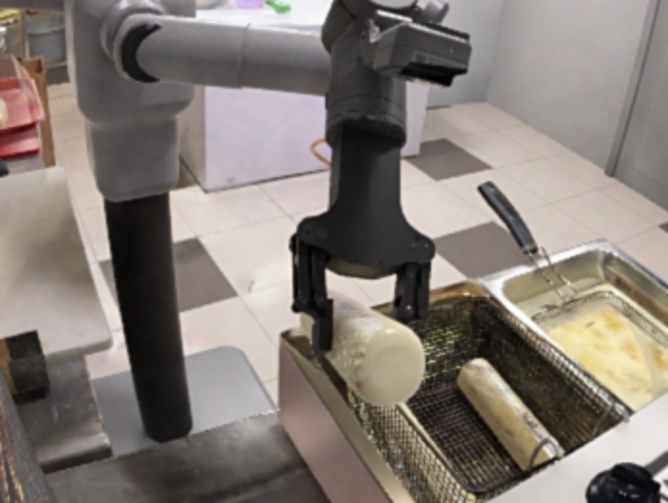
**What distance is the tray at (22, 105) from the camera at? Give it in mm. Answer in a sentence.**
The tray at (22, 105) is at a depth of 1327 mm.

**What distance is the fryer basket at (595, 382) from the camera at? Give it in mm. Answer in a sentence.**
The fryer basket at (595, 382) is at a depth of 544 mm.

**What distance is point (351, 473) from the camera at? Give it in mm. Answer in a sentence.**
Point (351, 473) is at a depth of 559 mm.

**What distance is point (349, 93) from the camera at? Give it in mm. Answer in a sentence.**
Point (349, 93) is at a depth of 400 mm.

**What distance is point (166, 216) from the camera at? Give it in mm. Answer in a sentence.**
Point (166, 216) is at a depth of 1128 mm.

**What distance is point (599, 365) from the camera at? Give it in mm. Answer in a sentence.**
Point (599, 365) is at a depth of 697 mm.

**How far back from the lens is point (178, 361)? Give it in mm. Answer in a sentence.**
The distance between the lens and point (178, 361) is 1317 mm.

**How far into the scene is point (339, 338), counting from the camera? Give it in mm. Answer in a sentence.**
Along the camera's viewing axis, point (339, 338) is 336 mm out.

